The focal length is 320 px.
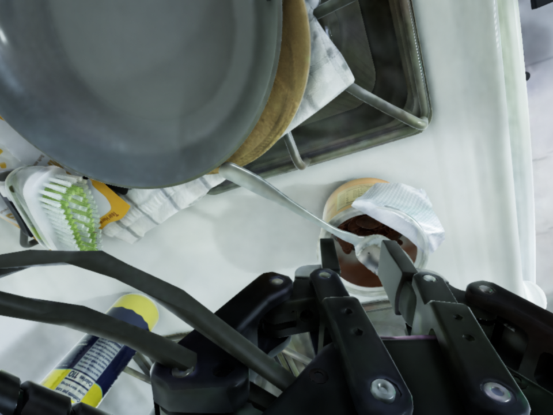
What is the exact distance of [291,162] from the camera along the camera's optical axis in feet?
0.96

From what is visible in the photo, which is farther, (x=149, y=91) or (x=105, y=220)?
(x=105, y=220)

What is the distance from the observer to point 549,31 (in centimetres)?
90.4

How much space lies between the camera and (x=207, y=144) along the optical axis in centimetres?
23.1

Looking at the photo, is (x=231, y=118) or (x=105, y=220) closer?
(x=231, y=118)

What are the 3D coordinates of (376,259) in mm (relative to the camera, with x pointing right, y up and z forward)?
(83, -42, 259)

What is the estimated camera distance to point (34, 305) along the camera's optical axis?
0.07m

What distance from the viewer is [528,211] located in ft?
1.29

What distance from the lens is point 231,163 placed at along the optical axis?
21.1 centimetres

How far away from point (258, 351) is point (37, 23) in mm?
271

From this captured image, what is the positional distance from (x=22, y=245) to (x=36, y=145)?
188 mm

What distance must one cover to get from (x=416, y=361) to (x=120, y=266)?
0.08 meters

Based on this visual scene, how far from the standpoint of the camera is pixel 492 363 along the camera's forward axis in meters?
0.07

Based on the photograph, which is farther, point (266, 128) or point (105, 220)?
point (105, 220)

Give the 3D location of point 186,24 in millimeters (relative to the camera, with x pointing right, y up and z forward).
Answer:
(-57, 119, 212)

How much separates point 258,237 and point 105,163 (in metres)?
0.16

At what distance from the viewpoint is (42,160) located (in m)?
0.28
